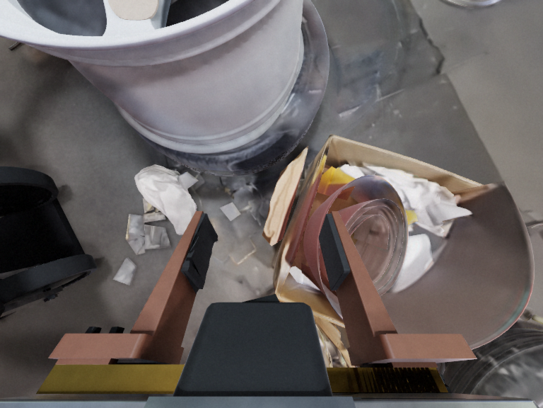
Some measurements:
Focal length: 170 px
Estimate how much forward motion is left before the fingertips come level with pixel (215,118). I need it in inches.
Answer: 10.5
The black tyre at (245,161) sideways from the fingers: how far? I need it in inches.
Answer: left 2.4
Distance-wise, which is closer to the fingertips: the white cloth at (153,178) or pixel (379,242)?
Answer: pixel (379,242)
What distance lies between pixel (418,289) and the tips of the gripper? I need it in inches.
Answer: 16.0
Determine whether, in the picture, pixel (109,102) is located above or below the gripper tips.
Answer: above
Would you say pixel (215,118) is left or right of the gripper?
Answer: left
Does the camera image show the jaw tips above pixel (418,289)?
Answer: yes
